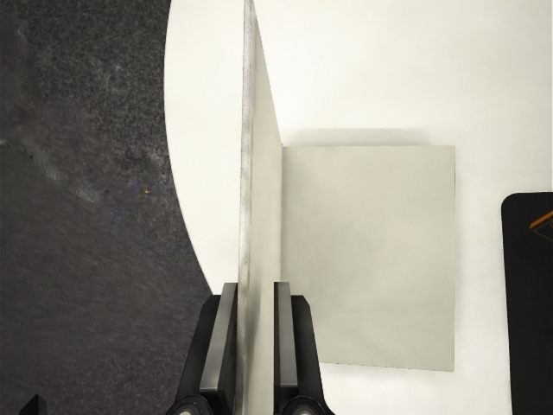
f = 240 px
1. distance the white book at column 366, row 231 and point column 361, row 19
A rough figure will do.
26 cm
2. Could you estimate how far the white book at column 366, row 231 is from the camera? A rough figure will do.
25 cm
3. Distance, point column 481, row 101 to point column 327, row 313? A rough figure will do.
30 cm
